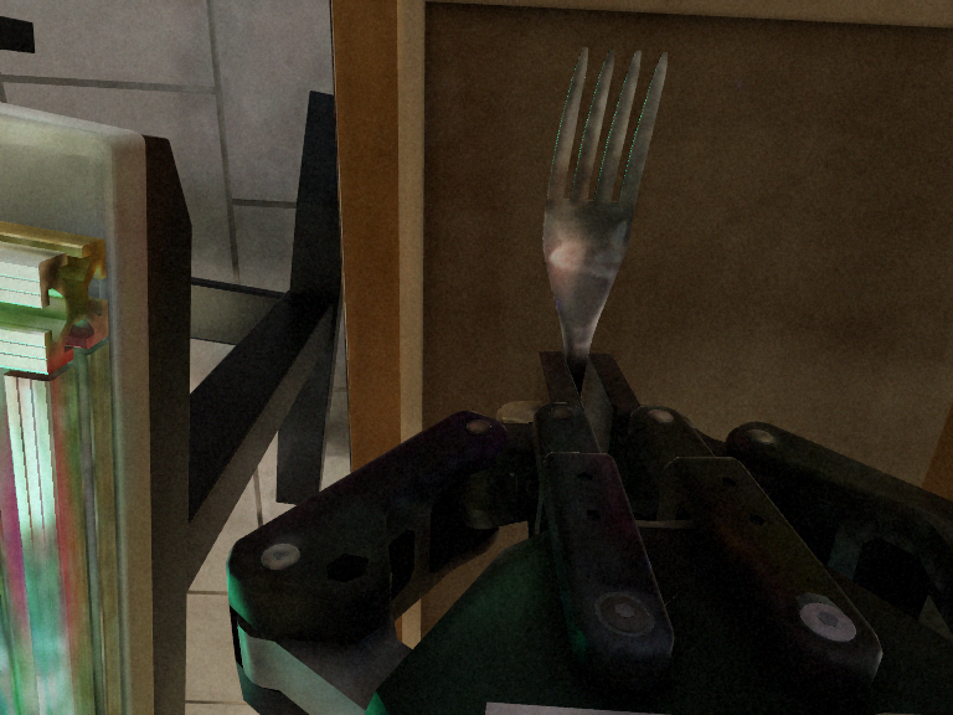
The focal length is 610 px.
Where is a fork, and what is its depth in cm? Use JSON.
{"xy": [582, 255], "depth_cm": 15.9}
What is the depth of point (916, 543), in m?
0.098
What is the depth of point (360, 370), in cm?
20.4
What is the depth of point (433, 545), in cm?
12.1
